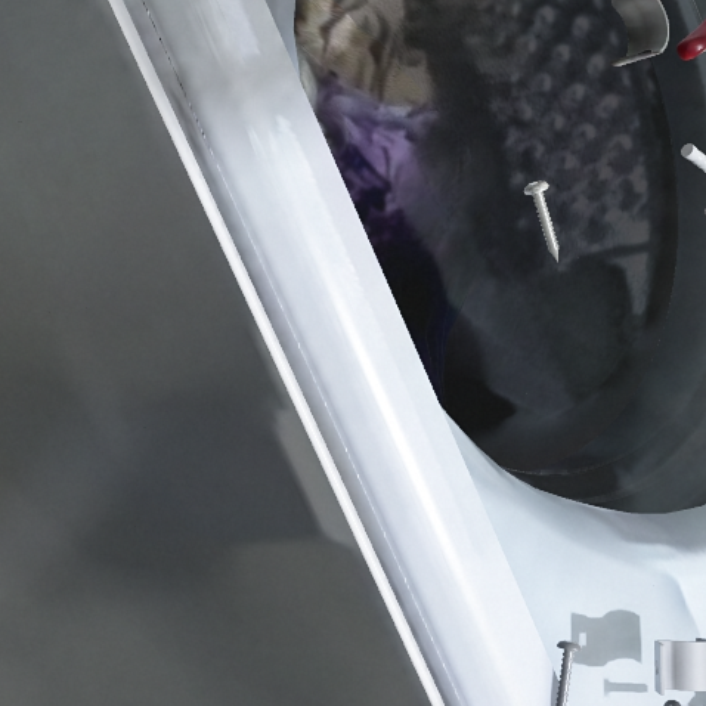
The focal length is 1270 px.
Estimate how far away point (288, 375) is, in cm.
38.7
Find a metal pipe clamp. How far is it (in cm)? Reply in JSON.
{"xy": [637, 18], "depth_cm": 49.1}
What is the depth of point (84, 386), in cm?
46.8
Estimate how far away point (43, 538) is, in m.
0.549
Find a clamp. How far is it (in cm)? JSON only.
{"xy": [681, 659], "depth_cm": 45.6}
